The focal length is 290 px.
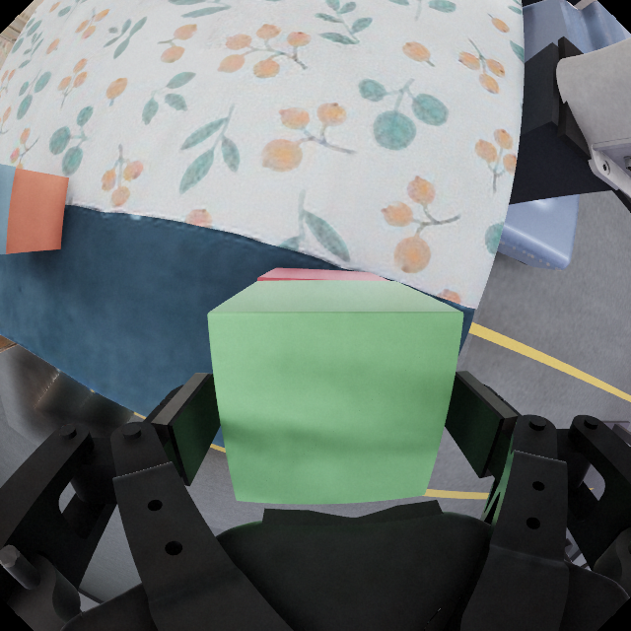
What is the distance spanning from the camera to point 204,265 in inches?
8.22

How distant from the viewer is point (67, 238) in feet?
0.655

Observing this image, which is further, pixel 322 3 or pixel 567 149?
pixel 567 149

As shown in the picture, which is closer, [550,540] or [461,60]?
[550,540]

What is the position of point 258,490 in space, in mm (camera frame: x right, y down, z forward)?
(-20, 60, 87)

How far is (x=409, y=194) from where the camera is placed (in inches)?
7.76

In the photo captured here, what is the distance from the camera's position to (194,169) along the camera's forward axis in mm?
191

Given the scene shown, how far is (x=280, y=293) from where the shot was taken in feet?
0.335

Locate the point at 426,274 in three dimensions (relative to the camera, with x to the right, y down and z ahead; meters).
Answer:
(0.085, -0.031, 0.211)

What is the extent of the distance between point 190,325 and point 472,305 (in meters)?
0.230

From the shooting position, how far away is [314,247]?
0.206 m

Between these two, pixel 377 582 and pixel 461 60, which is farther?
pixel 461 60

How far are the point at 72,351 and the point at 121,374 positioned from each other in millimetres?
69

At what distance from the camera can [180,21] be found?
0.501 feet

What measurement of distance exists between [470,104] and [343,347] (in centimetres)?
24.8

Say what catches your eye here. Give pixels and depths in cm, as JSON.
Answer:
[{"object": "green cube", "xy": [356, 364], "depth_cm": 7.6}, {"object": "orange cube", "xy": [37, 220], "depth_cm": 16.2}]

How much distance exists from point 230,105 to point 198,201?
83 millimetres

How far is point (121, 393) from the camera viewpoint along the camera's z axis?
0.234 metres
